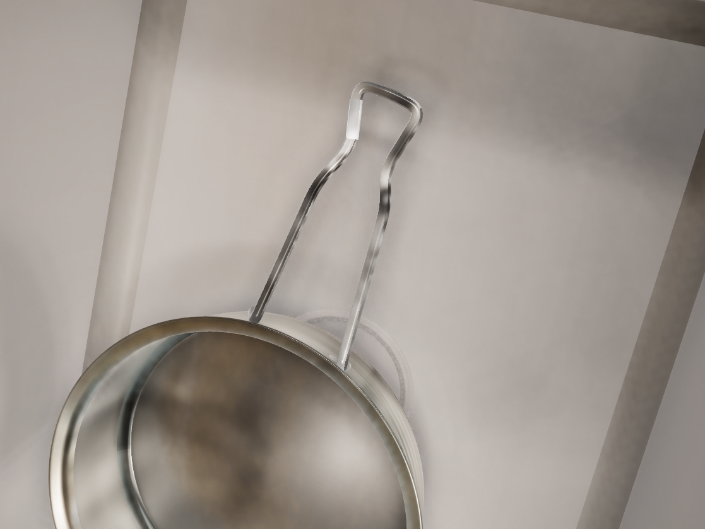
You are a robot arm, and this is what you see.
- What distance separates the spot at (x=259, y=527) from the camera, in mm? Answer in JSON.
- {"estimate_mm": 232}
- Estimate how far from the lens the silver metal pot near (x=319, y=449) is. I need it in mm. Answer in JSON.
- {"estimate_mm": 223}
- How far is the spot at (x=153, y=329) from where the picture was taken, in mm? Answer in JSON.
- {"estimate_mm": 199}
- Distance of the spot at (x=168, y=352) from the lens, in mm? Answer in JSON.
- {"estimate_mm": 231}
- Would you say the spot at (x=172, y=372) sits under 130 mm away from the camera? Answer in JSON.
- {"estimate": false}
